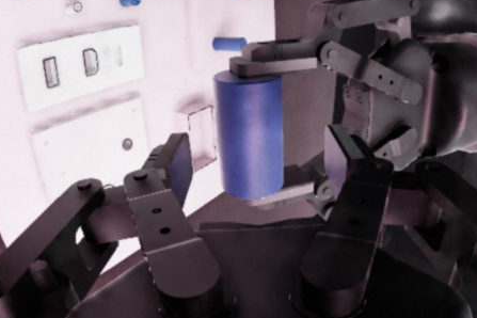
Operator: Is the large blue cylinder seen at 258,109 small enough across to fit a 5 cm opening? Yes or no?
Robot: Yes
